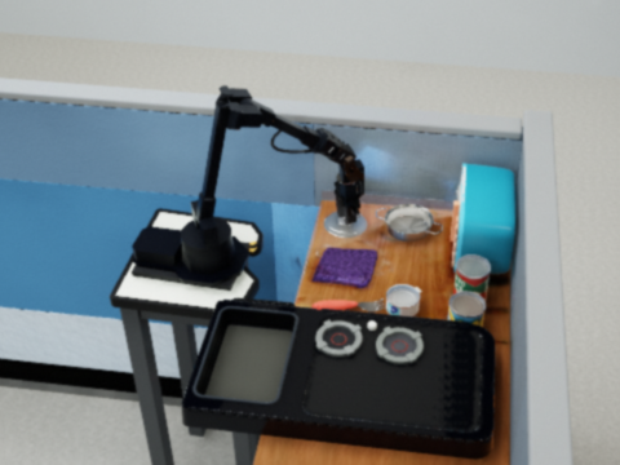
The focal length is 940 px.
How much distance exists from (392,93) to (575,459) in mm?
1868

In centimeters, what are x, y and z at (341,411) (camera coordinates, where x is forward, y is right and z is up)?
(158.6, 5.3, -30.1)

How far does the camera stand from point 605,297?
290.8 centimetres

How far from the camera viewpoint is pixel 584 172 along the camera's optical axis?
3.417 m

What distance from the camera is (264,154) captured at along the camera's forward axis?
205.9 cm

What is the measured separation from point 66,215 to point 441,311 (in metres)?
0.967

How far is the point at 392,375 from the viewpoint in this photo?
164.6cm

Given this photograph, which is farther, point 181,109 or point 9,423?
point 9,423

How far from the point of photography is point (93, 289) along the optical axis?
2421mm

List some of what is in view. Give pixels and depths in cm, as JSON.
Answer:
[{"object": "pineapple can", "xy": [463, 311], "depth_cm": 175.3}, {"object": "tomato sauce can", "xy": [472, 275], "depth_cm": 178.6}, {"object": "black toy stove", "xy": [301, 385], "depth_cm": 162.8}, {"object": "silver pot", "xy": [402, 222], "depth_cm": 203.7}, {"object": "purple cloth", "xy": [361, 265], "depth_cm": 192.5}, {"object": "silver lid", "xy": [337, 230], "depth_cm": 201.0}]

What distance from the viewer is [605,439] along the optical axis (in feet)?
8.164

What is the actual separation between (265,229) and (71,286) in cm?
57.2

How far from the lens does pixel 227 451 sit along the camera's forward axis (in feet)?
8.170

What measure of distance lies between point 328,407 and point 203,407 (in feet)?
0.693

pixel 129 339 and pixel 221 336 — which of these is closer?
pixel 221 336

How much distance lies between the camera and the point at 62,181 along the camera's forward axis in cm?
220.6

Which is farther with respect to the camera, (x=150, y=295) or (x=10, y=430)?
(x=10, y=430)

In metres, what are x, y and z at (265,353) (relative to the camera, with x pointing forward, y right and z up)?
(1.737, -0.082, -0.222)
